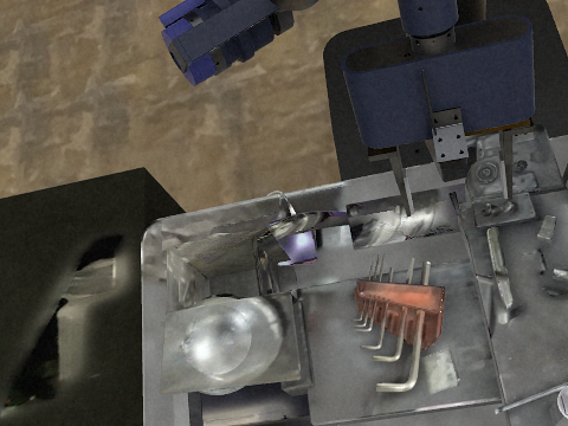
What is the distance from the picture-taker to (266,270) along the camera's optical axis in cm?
110.5

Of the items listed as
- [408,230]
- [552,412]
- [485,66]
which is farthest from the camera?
[408,230]

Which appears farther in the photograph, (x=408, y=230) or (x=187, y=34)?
(x=408, y=230)

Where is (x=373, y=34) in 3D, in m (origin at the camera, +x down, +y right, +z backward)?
(-0.462, 0.232, -1.821)

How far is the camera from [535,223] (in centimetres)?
83.8

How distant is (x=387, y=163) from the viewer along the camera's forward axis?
1.66 metres

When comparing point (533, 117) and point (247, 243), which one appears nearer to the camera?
point (247, 243)

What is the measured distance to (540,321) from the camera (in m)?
0.79

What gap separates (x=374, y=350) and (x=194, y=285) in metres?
0.40

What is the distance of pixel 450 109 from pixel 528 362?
1.079 ft

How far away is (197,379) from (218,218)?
15.74 inches

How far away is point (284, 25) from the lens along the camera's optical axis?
83.2 centimetres

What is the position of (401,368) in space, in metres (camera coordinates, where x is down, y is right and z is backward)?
(0.188, 0.142, -0.848)

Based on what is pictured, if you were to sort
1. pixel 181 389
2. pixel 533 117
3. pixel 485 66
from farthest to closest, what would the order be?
pixel 533 117, pixel 181 389, pixel 485 66

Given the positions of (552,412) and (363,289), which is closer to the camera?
(552,412)

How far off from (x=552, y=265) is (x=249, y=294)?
52.4cm

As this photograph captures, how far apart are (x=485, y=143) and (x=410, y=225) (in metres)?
0.15

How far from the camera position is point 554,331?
783 millimetres

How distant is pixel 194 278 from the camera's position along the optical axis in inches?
45.94

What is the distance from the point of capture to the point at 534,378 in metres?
0.77

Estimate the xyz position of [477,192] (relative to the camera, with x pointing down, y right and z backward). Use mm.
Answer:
(-27, 253, -918)

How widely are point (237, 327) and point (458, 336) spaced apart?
10.62 inches

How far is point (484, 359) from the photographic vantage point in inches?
32.63
